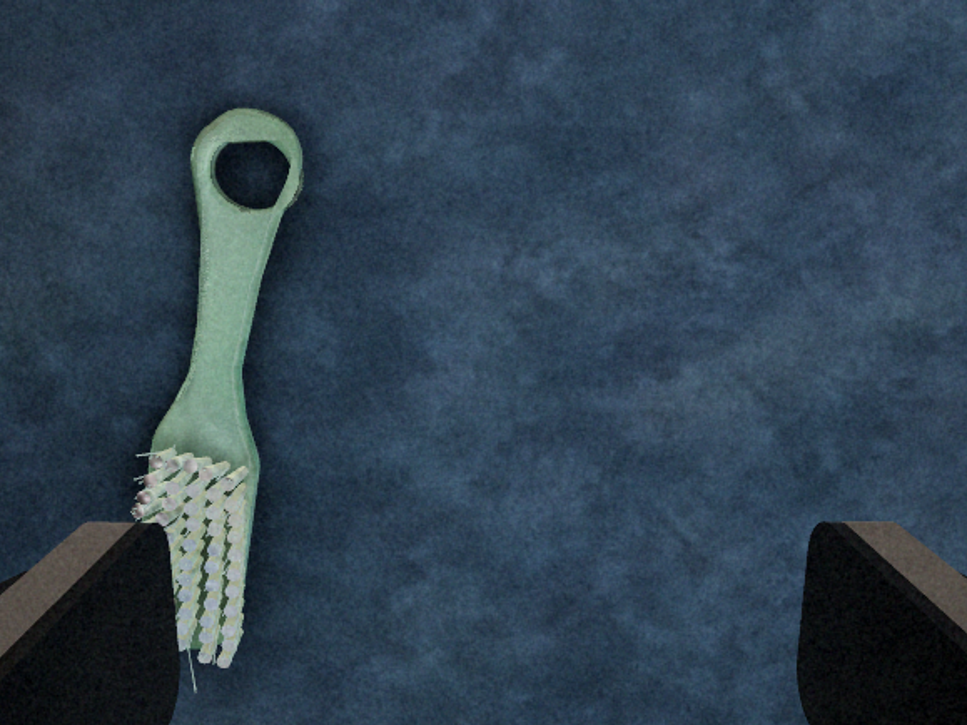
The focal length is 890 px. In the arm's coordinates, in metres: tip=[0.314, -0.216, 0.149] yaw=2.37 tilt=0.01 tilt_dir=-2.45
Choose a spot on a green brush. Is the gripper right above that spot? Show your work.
Green brush: pixel (214, 530)
Spot straight below the gripper: (477, 343)
Error right in the image ≈ -0.074 m
Error up in the image ≈ -0.049 m
Image right, in the arm's axes = (cos(yaw), sin(yaw)) = (cos(2.37), sin(2.37)) = (-0.717, 0.697)
Image up, in the arm's axes = (-sin(yaw), cos(yaw)) = (-0.697, -0.717)
Move = error right × image right + error up × image up = -0.074 × (-0.717, 0.697) + (-0.049) × (-0.697, -0.717) = (0.087, -0.016) m
Goal = tip + move = (0.314, -0.216) + (0.087, -0.016) = (0.401, -0.232) m
Distance to move = √(0.087² + (-0.016)²) = 0.088 m
Lined up (within 0.02 m)? 0.088 ≥ 0.02, so no
